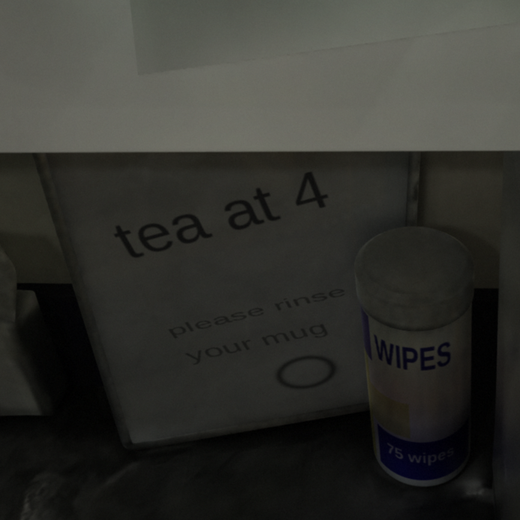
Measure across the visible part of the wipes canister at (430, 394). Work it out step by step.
Physical size: about 7.6 cm
Opposite edges: (368, 395), (470, 394)
Size in pixels = sqrt((470 - 368)^2 + (395 - 394)^2) = 102 px
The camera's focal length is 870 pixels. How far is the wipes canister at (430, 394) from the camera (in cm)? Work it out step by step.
Depth = focal length * physical size / size in pixels = 870 * 7.6 / 102 = 64.8 cm
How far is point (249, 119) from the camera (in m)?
0.25
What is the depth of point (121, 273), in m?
0.63
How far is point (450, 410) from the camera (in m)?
0.63
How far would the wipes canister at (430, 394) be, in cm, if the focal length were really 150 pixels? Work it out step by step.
Depth = focal length * physical size / size in pixels = 150 * 7.6 / 102 = 11.2 cm
